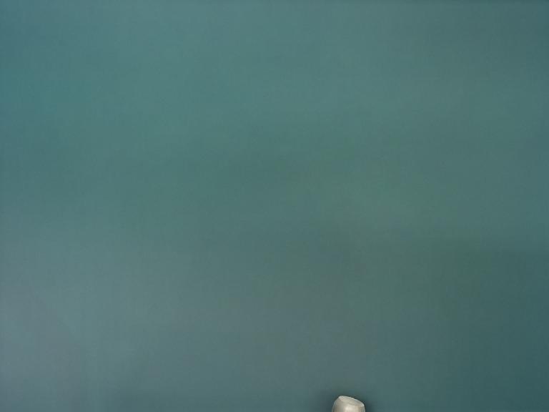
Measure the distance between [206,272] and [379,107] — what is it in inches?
1.43

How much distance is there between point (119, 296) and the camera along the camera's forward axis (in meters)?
0.103

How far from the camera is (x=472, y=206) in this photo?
98 millimetres

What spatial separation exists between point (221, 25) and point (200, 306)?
0.141 ft

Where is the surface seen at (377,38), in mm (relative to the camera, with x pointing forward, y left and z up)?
(94, -15, 24)

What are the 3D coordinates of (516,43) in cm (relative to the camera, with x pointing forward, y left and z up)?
(9.4, -3.5, 2.3)

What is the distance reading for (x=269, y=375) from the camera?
104 millimetres

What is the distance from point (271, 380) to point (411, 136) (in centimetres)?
4.4

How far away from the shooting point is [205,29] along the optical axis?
9.5cm

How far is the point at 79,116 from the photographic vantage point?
99mm

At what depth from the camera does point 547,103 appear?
0.311 feet

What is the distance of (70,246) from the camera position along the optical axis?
10.2 centimetres

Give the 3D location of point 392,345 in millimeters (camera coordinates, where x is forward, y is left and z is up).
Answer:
(102, -18, -22)

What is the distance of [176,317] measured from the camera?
103mm

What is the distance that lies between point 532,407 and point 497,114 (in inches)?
1.82

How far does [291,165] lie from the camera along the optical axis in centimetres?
9.8

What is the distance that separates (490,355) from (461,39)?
4.8 centimetres

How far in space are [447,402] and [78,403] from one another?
5.9 centimetres
